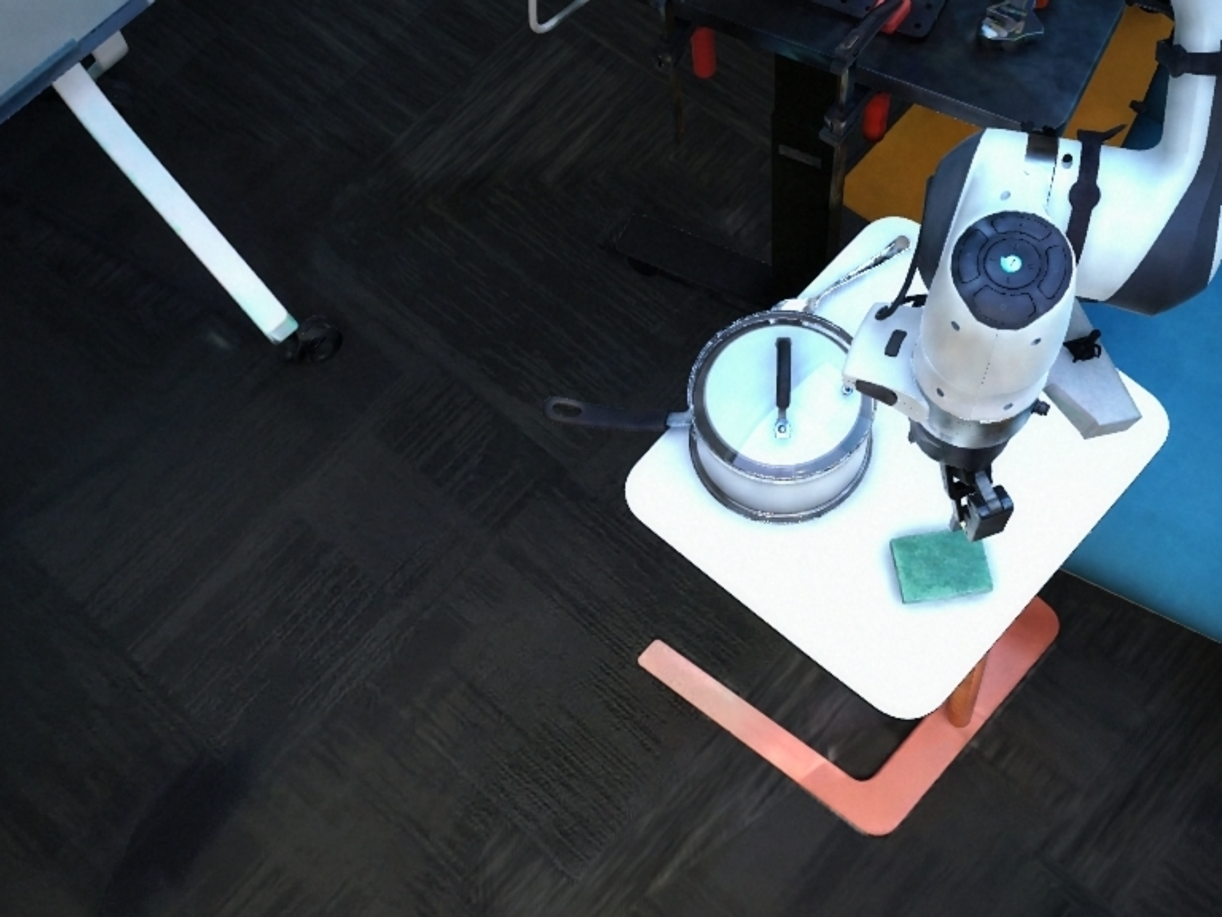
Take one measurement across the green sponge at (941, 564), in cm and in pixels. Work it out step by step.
Real size ≈ 8.1 cm
Opposite edges: (896, 572), (986, 558)
Apparent size = sqrt((986 - 896)^2 + (572 - 558)^2) = 91 px
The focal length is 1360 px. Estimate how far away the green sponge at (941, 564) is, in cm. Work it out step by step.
Distance = focal length * real size / apparent size = 1360 * 8.1 / 91 = 121.1 cm
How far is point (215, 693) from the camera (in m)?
1.909
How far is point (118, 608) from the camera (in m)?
1.973
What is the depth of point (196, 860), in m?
1.820
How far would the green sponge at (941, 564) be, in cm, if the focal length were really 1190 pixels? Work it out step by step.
Distance = focal length * real size / apparent size = 1190 * 8.1 / 91 = 105.9 cm
